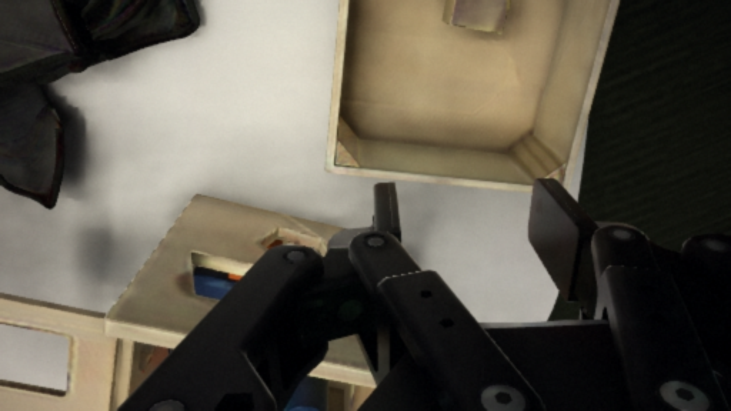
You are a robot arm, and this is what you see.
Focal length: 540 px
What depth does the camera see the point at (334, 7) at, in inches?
12.2in.

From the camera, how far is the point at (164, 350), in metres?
0.321m.

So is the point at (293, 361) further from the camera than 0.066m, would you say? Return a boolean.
True

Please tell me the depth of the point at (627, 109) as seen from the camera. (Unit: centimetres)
109.3cm.

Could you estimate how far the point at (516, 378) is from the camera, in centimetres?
7.7cm.

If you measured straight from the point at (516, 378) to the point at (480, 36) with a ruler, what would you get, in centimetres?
27.0cm.

